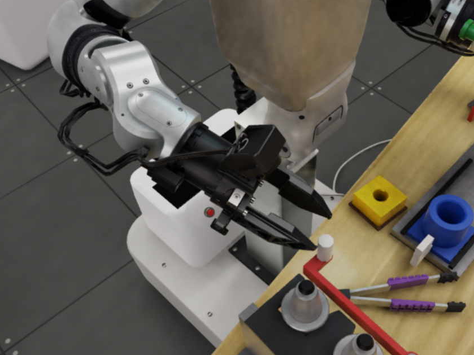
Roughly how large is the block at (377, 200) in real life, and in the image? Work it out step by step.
Actual size: about 5.7 cm
Edge pixels: (362, 187), (396, 217)
Size in the image = sqrt((396 - 362)^2 + (217 - 187)^2) = 45 px
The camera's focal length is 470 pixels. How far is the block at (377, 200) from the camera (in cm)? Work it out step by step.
Depth = focal length * actual size / size in the image = 470 * 5.7 / 45 = 59.5 cm
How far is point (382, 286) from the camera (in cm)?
53.3
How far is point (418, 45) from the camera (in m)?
1.994
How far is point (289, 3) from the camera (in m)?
0.472
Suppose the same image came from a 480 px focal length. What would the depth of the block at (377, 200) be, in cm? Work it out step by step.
Depth = focal length * actual size / size in the image = 480 * 5.7 / 45 = 60.8 cm
